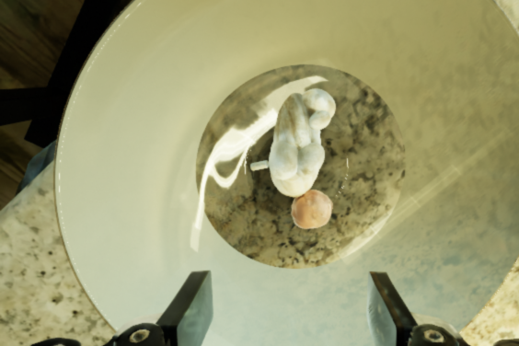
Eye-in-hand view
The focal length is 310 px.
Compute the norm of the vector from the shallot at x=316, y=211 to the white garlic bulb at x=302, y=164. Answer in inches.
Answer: 1.8 inches.
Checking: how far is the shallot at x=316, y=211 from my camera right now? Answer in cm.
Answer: 24.9 centimeters.
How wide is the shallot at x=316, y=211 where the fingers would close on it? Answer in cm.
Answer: 3.3 centimeters.
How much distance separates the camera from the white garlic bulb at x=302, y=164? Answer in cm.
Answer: 22.6 centimeters.
